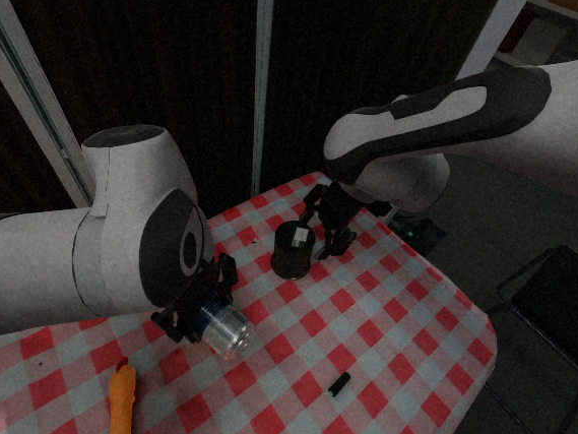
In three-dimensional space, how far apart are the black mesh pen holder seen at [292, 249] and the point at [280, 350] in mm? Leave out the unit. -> 183
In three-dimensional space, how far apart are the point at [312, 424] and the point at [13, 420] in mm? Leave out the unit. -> 432
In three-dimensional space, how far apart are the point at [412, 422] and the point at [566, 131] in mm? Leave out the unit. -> 510
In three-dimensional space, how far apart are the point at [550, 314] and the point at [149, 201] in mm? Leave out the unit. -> 1250
